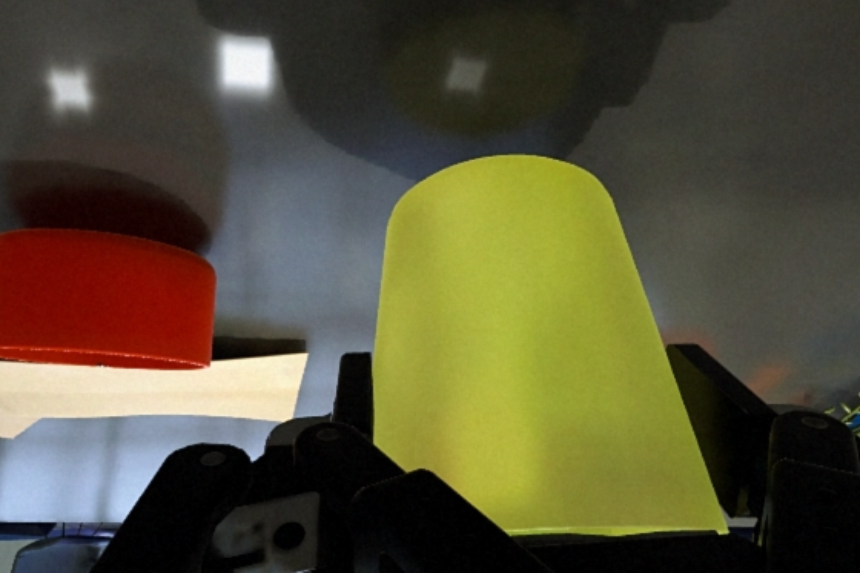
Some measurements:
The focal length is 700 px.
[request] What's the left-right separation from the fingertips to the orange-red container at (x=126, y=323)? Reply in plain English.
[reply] Laterally, the orange-red container lies away from the gripper tips by 10.1 cm left.
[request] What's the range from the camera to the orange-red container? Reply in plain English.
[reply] From the lens, the orange-red container is about 19.3 cm away.
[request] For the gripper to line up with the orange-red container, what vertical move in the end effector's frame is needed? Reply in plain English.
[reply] In the end effector's frame, the orange-red container's up/down displacement from the approach line is 0.4 cm up.
